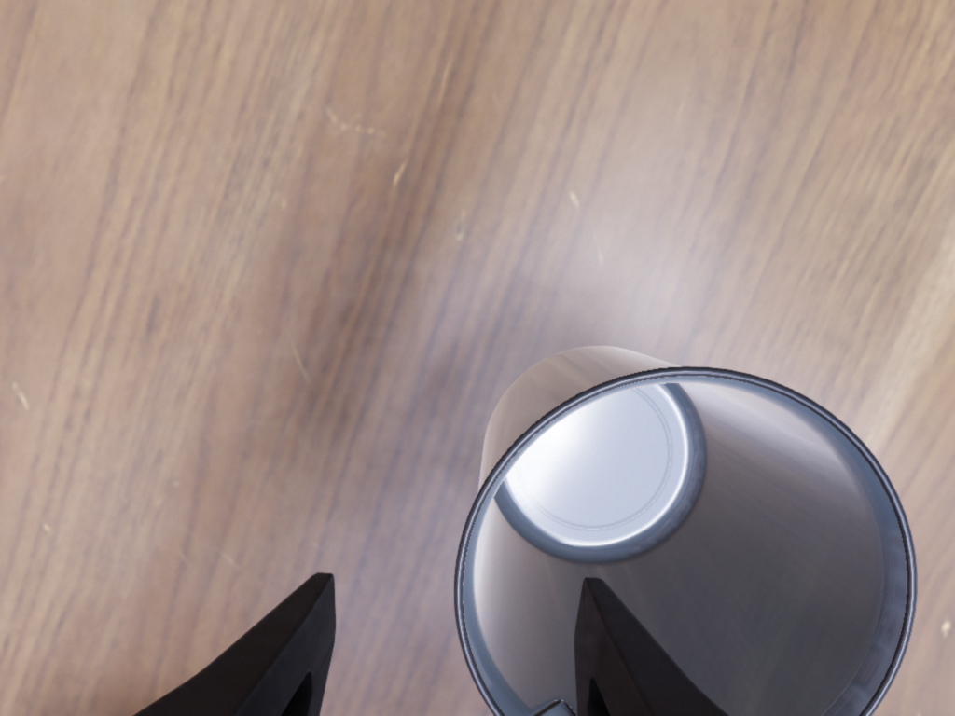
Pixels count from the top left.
<question>How far is it, along the gripper's heading, from the fingertips to the surface at <11, 702>? No need to be exact.</question>
<answer>About 6 centimeters, forward only.</answer>
<question>What about the surface at <441, 339>, within 4 centimeters of the jaw tips?</question>
<answer>Nope.</answer>
<question>In the tool frame, what's the up-or-down component of the offset to the surface at <11, 702> from the tool axis? No need to be exact.</question>
<answer>Target offset 11 centimeters down.</answer>
